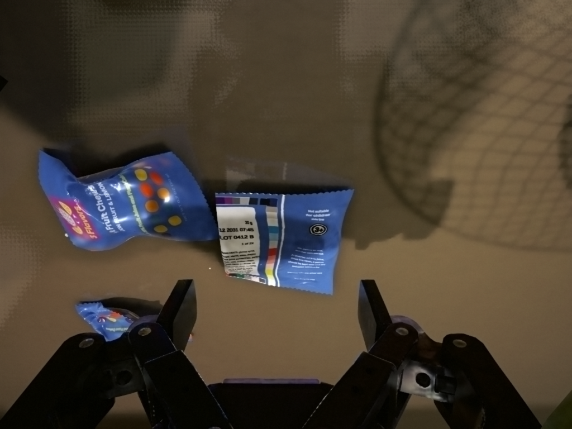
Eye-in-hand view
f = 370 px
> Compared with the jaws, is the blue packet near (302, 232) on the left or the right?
right
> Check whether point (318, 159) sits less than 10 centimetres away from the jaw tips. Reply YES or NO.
YES
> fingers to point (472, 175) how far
11.3 centimetres
